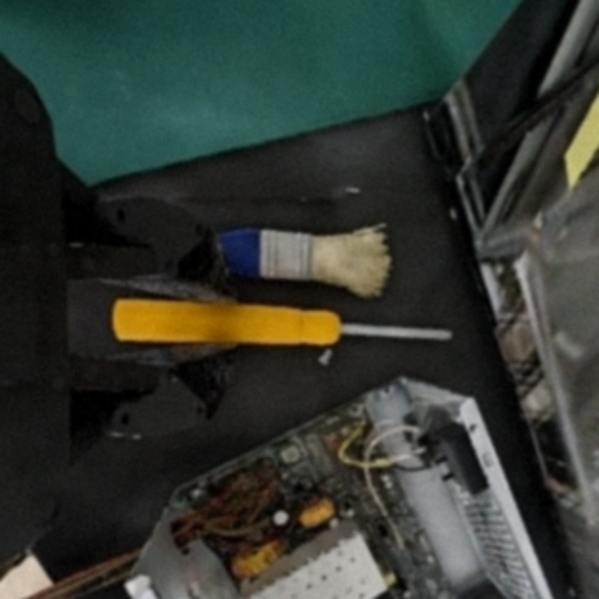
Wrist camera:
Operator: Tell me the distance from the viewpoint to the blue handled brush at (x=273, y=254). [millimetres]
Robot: 218 mm.
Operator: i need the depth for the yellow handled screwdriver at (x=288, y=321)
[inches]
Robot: 7.8 in.
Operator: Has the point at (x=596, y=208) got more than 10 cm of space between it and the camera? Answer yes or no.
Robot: Yes.
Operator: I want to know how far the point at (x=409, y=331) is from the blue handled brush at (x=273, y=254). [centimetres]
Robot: 8.3 cm.
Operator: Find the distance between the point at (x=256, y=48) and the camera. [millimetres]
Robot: 236 mm.
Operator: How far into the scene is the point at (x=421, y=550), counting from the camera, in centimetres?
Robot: 20.6 cm.
